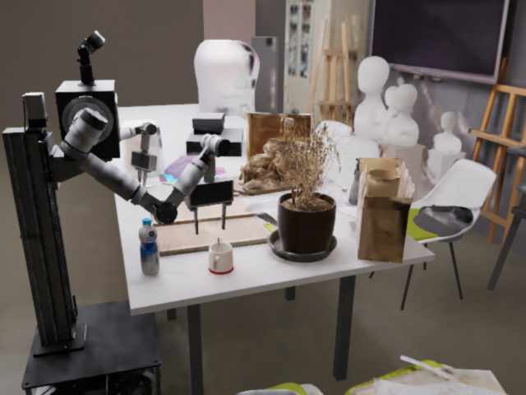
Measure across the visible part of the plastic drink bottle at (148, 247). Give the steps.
Actual span ≈ 18.3 cm
Endpoints: (146, 225), (151, 275)
Span in pixels = √((151 − 146)² + (275 − 225)²) = 50 px
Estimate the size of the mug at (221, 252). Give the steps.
Actual span ≈ 11.8 cm
Endpoints: (221, 241), (221, 273)
Span in pixels = 273 − 241 = 32 px
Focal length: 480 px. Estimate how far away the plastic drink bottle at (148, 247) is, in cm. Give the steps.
Depth = focal length × actual span ÷ span in pixels = 480 × 18.3 ÷ 50 = 175.7 cm
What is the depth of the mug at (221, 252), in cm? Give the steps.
Depth = focal length × actual span ÷ span in pixels = 480 × 11.8 ÷ 32 = 177.0 cm
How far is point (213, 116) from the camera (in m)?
3.31
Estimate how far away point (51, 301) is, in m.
1.88
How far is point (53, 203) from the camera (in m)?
1.77
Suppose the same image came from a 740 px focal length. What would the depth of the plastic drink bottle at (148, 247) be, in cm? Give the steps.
Depth = focal length × actual span ÷ span in pixels = 740 × 18.3 ÷ 50 = 270.8 cm
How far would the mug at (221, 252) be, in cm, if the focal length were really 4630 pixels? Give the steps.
Depth = focal length × actual span ÷ span in pixels = 4630 × 11.8 ÷ 32 = 1707.3 cm
